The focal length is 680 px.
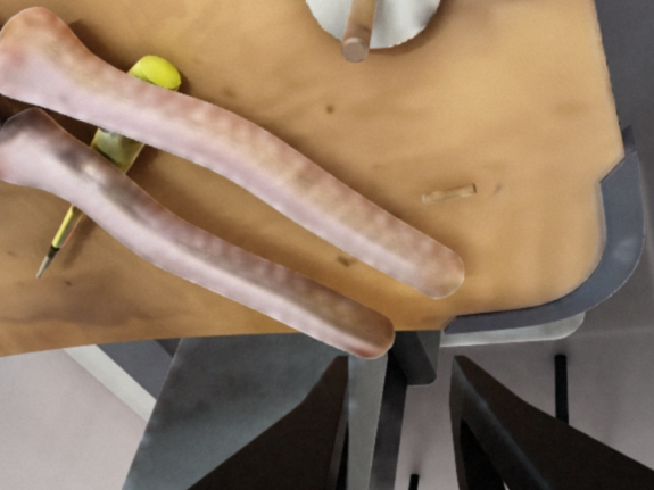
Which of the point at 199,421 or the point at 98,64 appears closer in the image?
the point at 98,64

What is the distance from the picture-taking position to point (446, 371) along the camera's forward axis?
1208 millimetres

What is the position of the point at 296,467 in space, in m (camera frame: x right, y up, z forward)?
(-0.004, -0.030, 0.093)

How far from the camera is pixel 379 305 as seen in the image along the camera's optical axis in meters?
0.25

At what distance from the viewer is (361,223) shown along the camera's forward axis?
0.18 metres

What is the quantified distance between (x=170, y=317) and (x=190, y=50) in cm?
13.3

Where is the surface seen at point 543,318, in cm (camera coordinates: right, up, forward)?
(7.7, -2.6, 24.0)

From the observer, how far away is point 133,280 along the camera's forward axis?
27.2 centimetres

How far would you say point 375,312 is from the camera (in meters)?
0.21

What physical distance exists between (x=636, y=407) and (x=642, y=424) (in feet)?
0.20

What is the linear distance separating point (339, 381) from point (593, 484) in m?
0.06

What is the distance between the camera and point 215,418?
509 millimetres

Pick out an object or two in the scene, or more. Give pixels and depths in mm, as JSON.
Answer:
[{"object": "pink handled pliers", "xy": [131, 108], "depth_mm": 172}, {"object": "small tan cylinder", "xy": [441, 197], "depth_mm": 204}]

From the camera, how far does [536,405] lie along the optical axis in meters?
1.24

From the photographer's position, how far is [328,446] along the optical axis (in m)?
0.10

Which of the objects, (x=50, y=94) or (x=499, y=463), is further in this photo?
(x=50, y=94)

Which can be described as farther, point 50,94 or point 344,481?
point 50,94

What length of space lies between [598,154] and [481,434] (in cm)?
9.8
